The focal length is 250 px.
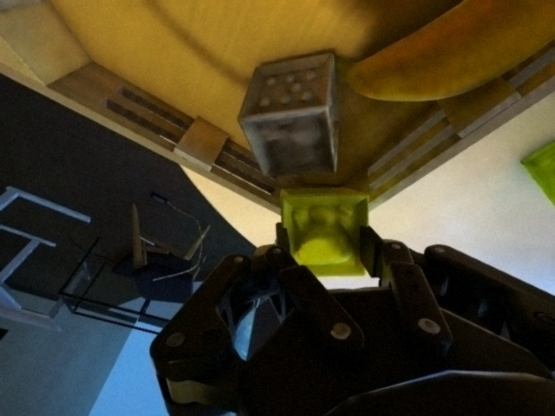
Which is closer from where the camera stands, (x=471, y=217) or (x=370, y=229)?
(x=370, y=229)

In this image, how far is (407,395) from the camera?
3.7 cm

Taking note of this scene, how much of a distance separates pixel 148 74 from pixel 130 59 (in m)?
0.015

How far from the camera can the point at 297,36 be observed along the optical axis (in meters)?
0.164

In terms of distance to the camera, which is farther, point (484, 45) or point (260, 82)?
point (260, 82)

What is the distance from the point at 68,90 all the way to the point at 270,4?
0.147 meters

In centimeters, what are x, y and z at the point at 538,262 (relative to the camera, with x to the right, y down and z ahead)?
(31.4, 6.5, 30.0)

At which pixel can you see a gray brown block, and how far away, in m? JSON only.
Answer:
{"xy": [304, 120], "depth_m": 0.143}

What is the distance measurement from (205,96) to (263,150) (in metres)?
0.079

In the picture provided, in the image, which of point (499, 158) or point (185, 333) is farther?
point (499, 158)

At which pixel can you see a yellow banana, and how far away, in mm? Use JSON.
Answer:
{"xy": [473, 32], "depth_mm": 120}

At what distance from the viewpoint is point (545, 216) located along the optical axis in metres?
0.248

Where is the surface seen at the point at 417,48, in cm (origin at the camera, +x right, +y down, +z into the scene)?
(7.5, -8.6, 13.4)

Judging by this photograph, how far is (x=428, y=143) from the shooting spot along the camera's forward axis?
17.2cm

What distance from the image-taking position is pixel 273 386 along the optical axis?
0.208ft

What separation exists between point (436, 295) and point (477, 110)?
4.14 inches

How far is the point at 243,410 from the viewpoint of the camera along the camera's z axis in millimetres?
62

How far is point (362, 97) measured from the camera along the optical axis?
0.610ft

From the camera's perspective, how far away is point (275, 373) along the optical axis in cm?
6.7

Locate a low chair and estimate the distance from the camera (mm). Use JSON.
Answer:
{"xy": [180, 289], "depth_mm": 1892}
